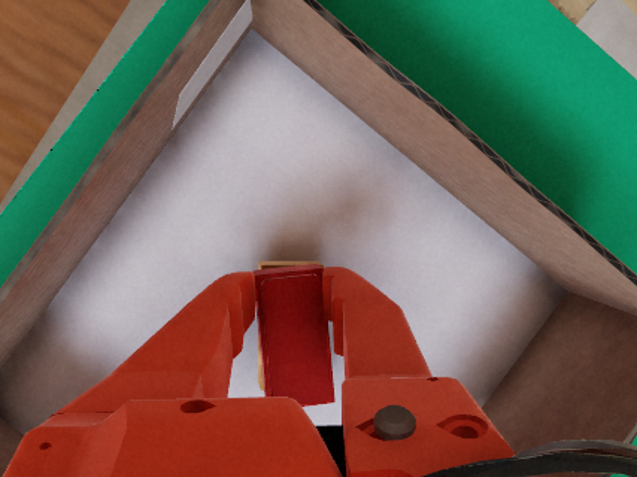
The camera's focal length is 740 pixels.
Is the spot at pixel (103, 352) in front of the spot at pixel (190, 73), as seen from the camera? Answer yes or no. No
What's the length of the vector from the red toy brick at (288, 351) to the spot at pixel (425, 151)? 0.056 metres
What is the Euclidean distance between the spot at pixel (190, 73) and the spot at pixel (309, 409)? 0.093 metres
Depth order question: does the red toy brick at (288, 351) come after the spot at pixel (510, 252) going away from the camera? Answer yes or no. No
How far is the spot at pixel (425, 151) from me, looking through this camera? 0.173 metres
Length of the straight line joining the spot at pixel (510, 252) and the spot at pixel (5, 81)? 0.141 metres
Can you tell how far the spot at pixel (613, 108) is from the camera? 0.207 metres
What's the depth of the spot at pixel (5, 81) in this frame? 0.191 metres
